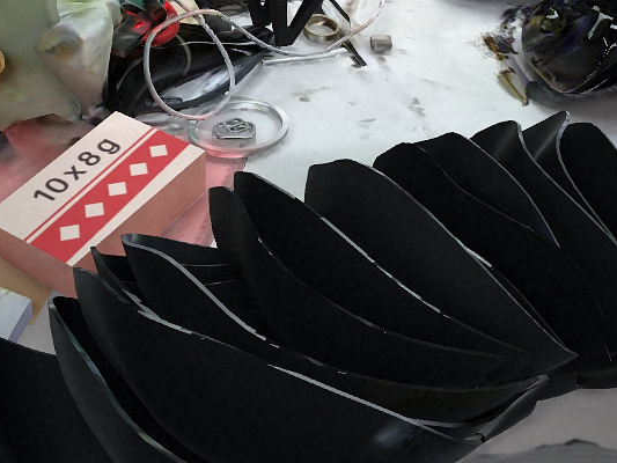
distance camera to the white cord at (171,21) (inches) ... 21
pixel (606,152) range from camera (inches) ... 13
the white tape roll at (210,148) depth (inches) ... 21
